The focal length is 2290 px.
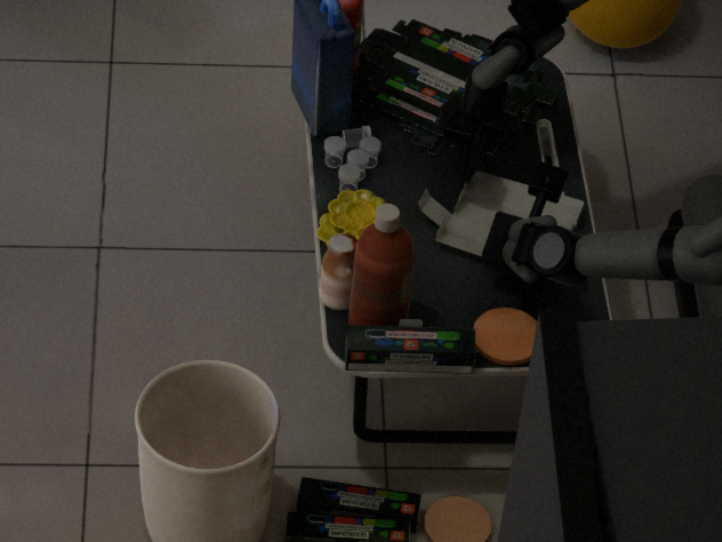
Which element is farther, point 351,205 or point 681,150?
point 681,150

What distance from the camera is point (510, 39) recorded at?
299.2 cm

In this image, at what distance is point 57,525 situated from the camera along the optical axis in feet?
9.872

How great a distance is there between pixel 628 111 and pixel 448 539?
90.0cm

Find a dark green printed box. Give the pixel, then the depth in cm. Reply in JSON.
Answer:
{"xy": [434, 342], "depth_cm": 286.6}

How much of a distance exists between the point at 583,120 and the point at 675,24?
11.49 inches

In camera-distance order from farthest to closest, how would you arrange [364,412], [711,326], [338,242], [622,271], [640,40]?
1. [640,40]
2. [364,412]
3. [338,242]
4. [622,271]
5. [711,326]

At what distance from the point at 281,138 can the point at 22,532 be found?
0.822 meters

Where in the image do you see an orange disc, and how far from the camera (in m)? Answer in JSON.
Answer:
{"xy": [448, 527], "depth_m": 3.033}

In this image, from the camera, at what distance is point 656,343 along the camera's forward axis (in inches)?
98.76

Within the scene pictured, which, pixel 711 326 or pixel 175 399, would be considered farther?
pixel 175 399

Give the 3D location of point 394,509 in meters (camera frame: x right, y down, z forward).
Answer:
(0.044, 0.313, 3.017)

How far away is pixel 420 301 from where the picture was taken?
2975mm

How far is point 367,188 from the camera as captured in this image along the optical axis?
10.200 feet

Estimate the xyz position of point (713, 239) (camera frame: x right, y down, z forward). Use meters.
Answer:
(0.400, -0.036, 2.602)

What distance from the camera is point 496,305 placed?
2.978 m

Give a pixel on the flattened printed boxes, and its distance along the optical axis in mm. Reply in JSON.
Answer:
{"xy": [406, 62], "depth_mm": 3257}

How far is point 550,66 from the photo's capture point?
10.816 ft

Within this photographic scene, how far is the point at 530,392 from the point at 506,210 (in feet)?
1.844

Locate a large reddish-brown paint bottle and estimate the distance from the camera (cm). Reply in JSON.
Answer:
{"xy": [376, 287], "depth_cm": 283.4}

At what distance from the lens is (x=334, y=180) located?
311.5 cm

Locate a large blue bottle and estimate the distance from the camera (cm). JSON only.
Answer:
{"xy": [313, 46], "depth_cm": 305.3}

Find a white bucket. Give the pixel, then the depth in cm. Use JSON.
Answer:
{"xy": [181, 413], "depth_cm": 297.3}
